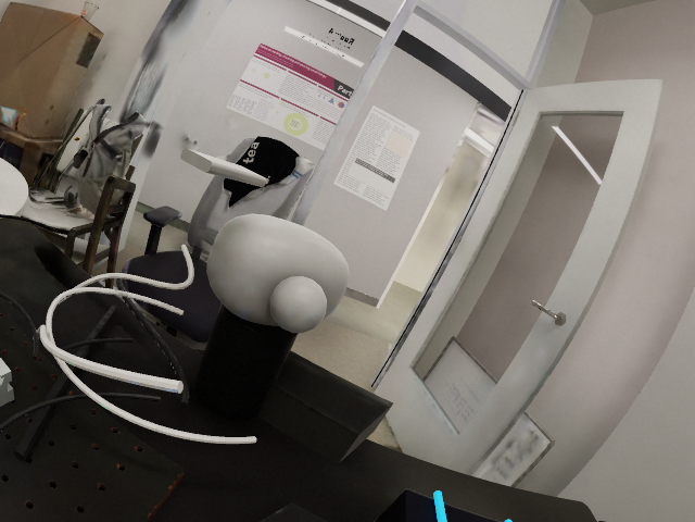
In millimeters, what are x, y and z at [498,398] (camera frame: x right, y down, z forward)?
(620, 562, 1197)

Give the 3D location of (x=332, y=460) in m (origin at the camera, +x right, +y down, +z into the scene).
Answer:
(-0.015, 0.206, 0.305)

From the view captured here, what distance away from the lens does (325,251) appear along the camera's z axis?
0.929 ft

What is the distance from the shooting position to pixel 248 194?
4.504 ft

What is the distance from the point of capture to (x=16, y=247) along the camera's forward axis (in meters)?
0.309

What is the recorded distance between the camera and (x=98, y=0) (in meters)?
1.039

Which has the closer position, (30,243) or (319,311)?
(319,311)

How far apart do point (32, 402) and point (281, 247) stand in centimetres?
24.6

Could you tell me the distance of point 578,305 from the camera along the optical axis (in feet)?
3.373

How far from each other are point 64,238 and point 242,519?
1.050 meters

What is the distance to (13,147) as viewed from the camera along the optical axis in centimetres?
82.1

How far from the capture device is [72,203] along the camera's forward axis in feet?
3.276

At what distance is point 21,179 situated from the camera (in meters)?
0.601

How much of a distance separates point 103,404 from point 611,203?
147.8 centimetres

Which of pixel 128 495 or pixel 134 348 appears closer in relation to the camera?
pixel 128 495

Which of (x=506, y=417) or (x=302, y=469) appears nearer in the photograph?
(x=302, y=469)

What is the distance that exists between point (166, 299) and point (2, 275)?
81.1cm
